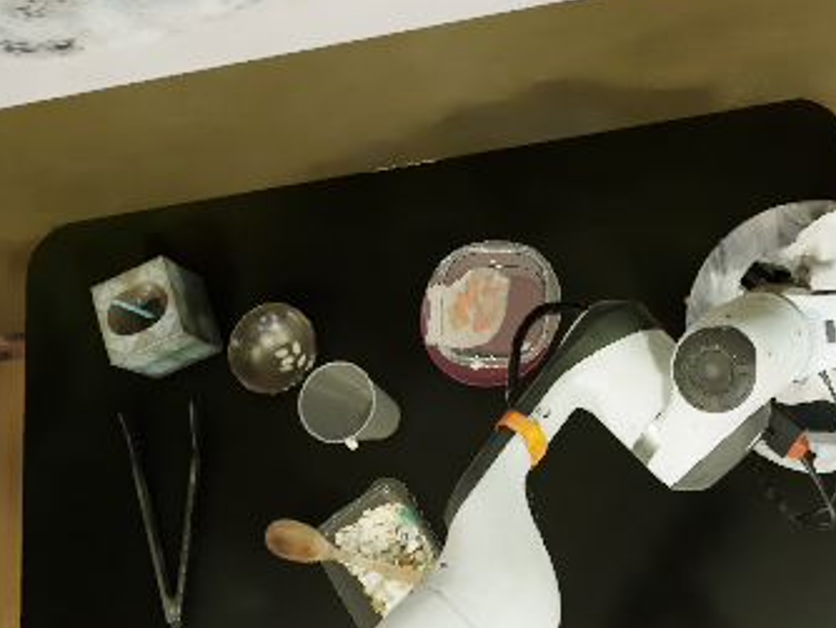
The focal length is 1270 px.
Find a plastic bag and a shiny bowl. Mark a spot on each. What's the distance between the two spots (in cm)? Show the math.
Plastic bag: at (461, 308), depth ≈ 164.2 cm
Shiny bowl: at (254, 374), depth ≈ 173.6 cm
Gap across the image ≈ 30.5 cm
Depth gap = 173.6 - 164.2 = 9.4 cm
Total distance = sqrt(gap across the image^2 + depth gap^2) = sqrt(30.5^2 + 9.4^2) = 31.9 cm
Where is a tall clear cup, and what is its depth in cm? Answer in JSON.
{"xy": [321, 404], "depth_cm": 160.6}
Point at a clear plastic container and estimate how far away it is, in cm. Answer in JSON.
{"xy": [516, 263], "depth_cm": 167.7}
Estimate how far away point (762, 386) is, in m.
1.004
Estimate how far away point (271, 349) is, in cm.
176.3
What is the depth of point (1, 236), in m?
1.930
